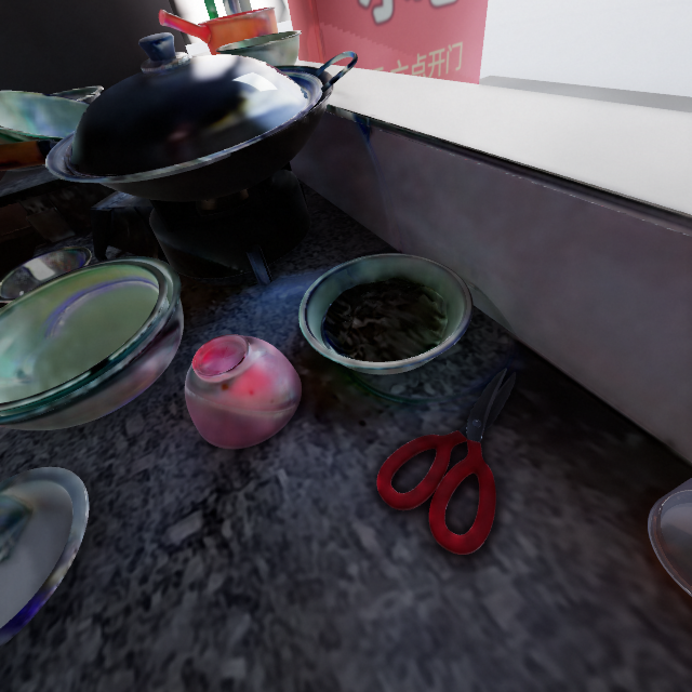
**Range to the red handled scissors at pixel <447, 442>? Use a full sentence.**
Measured from the camera, the red handled scissors at pixel <447, 442> is 301 mm away.

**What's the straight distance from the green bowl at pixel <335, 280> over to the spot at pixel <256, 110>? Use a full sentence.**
The distance from the green bowl at pixel <335, 280> to the spot at pixel <256, 110> is 206 mm.

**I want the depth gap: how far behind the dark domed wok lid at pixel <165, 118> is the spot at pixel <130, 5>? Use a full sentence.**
With the dark domed wok lid at pixel <165, 118> set to zero depth, the spot at pixel <130, 5> sits at 959 mm.

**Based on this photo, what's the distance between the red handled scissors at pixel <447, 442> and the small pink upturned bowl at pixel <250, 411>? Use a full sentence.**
The real-world distance between the red handled scissors at pixel <447, 442> and the small pink upturned bowl at pixel <250, 411> is approximately 182 mm.

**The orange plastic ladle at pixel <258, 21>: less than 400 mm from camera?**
No

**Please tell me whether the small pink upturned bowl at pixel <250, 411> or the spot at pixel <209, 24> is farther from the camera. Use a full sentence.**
Seen from the camera, of the small pink upturned bowl at pixel <250, 411> and the spot at pixel <209, 24> the further one is the spot at pixel <209, 24>.

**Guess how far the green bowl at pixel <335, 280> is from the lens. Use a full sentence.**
The distance from the camera to the green bowl at pixel <335, 280> is 430 mm.

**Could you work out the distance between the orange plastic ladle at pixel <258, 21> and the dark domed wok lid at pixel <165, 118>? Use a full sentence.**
distance from the orange plastic ladle at pixel <258, 21> to the dark domed wok lid at pixel <165, 118> is roughly 703 mm

